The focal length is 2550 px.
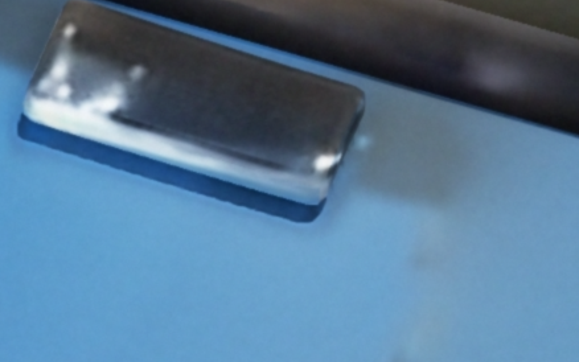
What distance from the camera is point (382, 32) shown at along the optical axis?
0.346 metres

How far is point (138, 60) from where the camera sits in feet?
1.119

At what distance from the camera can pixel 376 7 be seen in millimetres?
342

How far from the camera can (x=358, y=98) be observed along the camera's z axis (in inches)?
13.41

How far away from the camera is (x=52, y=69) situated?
0.340m

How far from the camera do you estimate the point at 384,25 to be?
344mm

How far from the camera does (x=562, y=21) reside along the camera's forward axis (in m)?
0.337

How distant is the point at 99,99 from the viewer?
0.338 meters
